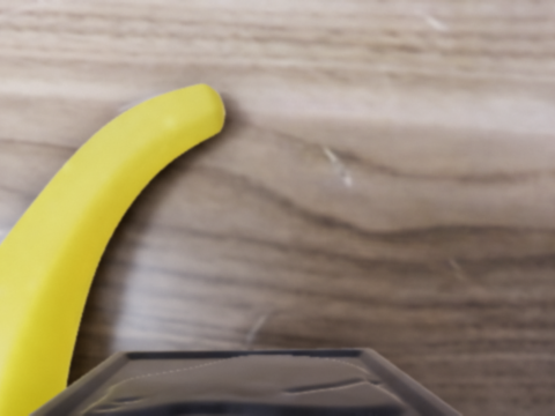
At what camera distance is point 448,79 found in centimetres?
15.1

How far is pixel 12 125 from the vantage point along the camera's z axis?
14.2cm

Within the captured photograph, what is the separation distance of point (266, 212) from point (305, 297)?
0.027 m

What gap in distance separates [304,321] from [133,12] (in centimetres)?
10.7

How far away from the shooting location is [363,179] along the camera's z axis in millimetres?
147

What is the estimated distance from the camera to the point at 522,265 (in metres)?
0.147

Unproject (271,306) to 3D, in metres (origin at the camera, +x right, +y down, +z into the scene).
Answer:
(-0.002, 0.029, 0.141)

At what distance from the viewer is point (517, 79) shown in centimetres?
15.3

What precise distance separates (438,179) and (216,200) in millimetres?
66

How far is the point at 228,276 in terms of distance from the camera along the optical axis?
0.464 feet

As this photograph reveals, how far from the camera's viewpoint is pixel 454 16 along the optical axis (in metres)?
0.154

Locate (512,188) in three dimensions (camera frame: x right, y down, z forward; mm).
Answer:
(69, -6, 149)

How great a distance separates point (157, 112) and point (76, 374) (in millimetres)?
78

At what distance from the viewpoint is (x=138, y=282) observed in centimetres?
14.0
